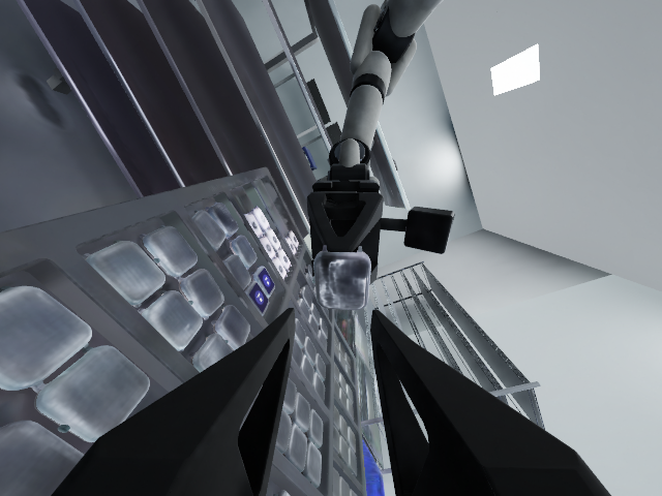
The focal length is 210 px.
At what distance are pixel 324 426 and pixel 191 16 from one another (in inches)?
56.30

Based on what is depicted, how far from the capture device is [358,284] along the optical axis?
0.140 m

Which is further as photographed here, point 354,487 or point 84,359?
point 354,487

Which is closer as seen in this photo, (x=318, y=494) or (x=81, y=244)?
(x=81, y=244)

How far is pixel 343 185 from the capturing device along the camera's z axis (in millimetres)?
210

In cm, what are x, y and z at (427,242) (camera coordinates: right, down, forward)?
(10.0, -0.6, 22.1)

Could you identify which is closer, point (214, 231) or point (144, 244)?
point (144, 244)

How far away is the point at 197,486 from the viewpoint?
0.118ft

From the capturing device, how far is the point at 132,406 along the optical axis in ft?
0.443

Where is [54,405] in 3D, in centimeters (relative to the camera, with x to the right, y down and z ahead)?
(-13.9, 7.9, 10.7)

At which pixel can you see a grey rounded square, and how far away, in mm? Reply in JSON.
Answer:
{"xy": [101, 385], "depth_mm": 125}

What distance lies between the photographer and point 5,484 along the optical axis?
8.9cm

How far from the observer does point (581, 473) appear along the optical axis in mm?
33

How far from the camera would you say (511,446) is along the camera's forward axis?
0.037 meters

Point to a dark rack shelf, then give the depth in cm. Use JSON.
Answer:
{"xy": [227, 40], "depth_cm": 65.0}

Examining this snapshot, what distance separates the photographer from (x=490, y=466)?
0.111ft

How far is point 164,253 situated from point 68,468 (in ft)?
0.449

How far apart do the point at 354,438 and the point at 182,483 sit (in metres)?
0.621

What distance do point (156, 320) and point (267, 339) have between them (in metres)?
0.148
